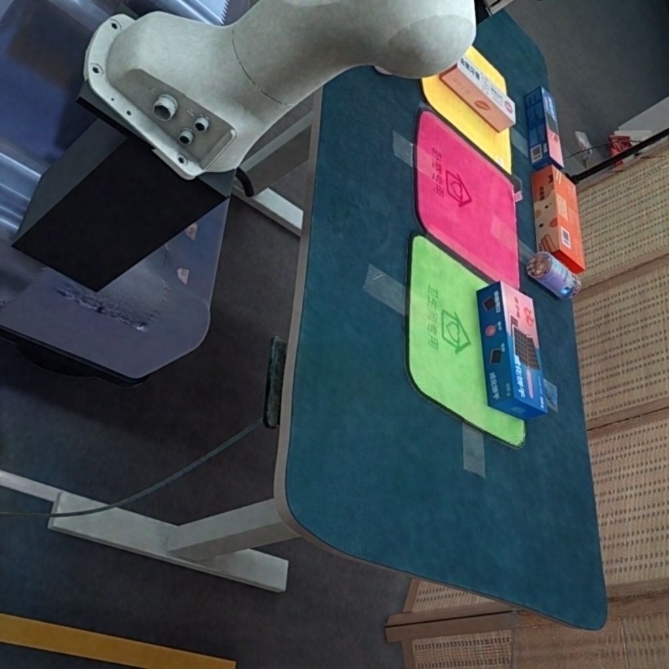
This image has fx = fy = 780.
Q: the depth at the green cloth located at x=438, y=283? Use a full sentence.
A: From the lens, the green cloth located at x=438, y=283 is about 4.1 feet away.
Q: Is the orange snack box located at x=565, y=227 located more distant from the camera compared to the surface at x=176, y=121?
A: yes
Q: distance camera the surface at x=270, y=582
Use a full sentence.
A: Relative to the camera, the surface at x=270, y=582 sits at a depth of 5.7 feet.
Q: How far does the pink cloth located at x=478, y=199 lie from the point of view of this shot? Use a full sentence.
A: The camera sees the pink cloth located at x=478, y=199 at a depth of 4.7 feet.
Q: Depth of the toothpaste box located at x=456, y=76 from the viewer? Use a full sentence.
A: In camera coordinates, the toothpaste box located at x=456, y=76 has a depth of 4.8 feet.
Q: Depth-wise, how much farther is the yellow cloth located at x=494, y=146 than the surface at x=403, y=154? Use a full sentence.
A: The offset in depth of the yellow cloth located at x=494, y=146 relative to the surface at x=403, y=154 is 0.8 feet.
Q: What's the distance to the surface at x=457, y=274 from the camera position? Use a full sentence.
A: Measured from the camera, the surface at x=457, y=274 is 4.2 feet away.
